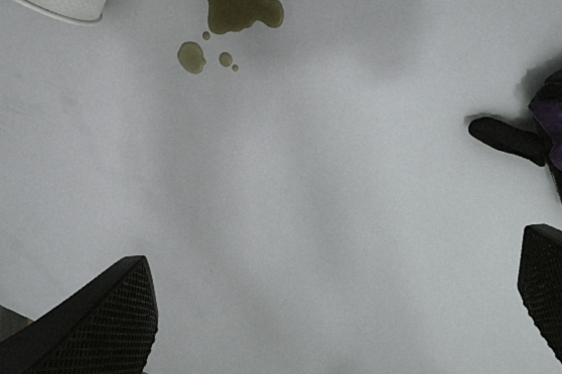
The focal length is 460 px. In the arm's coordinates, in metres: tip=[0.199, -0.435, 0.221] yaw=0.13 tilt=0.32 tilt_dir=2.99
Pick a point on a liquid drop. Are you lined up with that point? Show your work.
Liquid drop: at (194, 62)
Where the gripper would land: (400, 129)
Offset right in the picture: about -0.130 m
Offset up in the picture: about 0.042 m
Picture right, in the arm's axes = (cos(yaw), sin(yaw)) = (cos(0.13), sin(0.13)) = (0.992, 0.130)
Picture up, in the arm's axes = (-sin(yaw), cos(yaw)) = (-0.130, 0.992)
Move = offset right * picture right + offset up * picture up = -0.130 * (0.992, 0.130) + 0.042 * (-0.130, 0.992) = (-0.134, 0.025) m
New position = tip + move = (0.199, -0.435) + (-0.134, 0.025) = (0.065, -0.410) m
Distance to move = sqrt((-0.134)^2 + 0.025^2) = 0.136 m
Lined up (within 0.02 m)? 0.136 >= 0.02, so no
